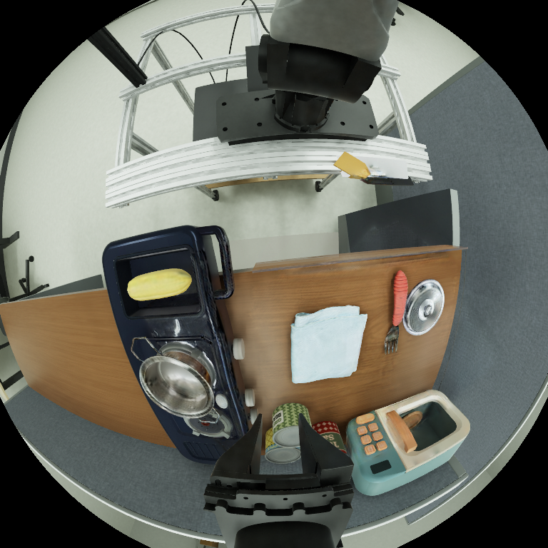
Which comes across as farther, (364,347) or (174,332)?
(364,347)

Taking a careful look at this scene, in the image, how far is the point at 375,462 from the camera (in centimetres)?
19.3

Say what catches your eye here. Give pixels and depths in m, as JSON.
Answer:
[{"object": "silver pot lid", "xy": [414, 319], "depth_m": 0.269}, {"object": "red handled fork", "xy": [397, 315], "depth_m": 0.254}, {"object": "teal toy microwave", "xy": [392, 462], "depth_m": 0.182}, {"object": "light blue cloth", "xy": [314, 343], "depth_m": 0.262}, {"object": "yellow food", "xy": [140, 291], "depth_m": 0.206}, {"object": "silver metal pot", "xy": [178, 395], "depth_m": 0.223}]

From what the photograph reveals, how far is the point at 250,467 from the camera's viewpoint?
8.6cm

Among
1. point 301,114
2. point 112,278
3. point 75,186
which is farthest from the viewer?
point 75,186

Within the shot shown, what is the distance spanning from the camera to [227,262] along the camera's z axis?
21.4 centimetres

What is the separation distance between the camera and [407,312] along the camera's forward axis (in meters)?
0.267

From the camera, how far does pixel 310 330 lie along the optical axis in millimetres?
258

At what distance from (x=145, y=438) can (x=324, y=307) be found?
1.712ft

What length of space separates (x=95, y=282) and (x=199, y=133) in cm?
106.8

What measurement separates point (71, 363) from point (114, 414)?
159 millimetres

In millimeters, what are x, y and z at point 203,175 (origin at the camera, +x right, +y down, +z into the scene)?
(-87, -122, 227)

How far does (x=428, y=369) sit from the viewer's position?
0.296m

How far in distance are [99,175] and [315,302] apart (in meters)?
1.434

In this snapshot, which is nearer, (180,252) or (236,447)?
(236,447)

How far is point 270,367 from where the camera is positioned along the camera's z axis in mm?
280

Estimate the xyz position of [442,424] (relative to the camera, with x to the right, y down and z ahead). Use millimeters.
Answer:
(341, 306, 238)

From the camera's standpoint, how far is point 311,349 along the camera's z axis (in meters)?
0.265
